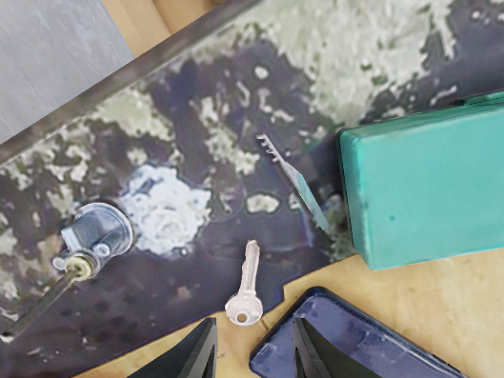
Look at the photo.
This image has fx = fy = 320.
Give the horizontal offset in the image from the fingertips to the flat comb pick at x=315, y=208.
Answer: From here, 34mm right.
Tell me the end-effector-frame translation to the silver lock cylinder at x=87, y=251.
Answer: Go 86mm left, 23mm up and 31mm forward.
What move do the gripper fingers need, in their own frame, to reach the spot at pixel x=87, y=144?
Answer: Should be 87mm left, 73mm up and 55mm forward.
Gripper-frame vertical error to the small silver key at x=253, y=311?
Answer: You'd move 31mm down.
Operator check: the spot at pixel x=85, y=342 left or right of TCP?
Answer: Left!
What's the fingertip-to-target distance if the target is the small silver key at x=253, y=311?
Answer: My estimate: 60mm.
